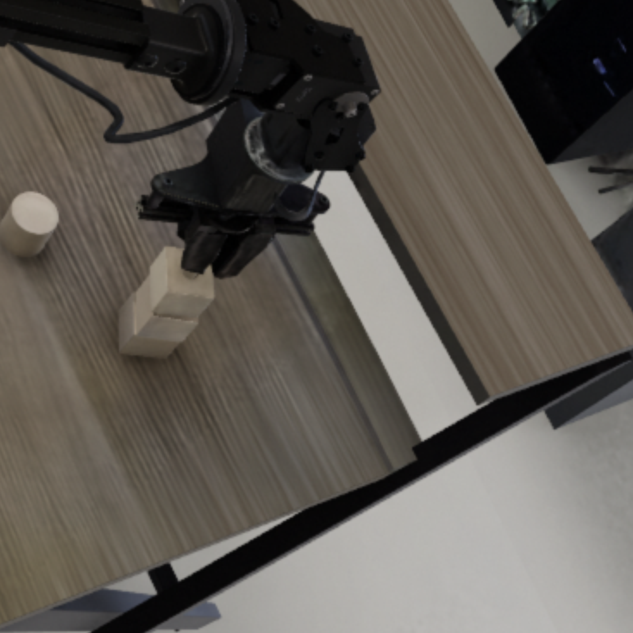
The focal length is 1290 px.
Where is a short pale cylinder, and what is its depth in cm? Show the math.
Position in the image: (18, 233)
Edges: (10, 252), (45, 196)
Apparent span = √((45 − 10)² + (252 − 196)²) = 66 px
True span ≈ 4.0 cm
Distance from the camera = focal length × true span ÷ apparent span = 1290 × 4.0 ÷ 66 = 78.2 cm
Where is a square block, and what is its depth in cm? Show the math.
Position in the image: (166, 300)
Edges: (150, 282), (213, 282)
Apparent span = 213 − 150 = 63 px
True span ≈ 3.8 cm
Distance from the camera = focal length × true span ÷ apparent span = 1290 × 3.8 ÷ 63 = 77.8 cm
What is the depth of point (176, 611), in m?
0.92
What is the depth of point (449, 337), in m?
0.78
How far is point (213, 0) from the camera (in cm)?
55.0
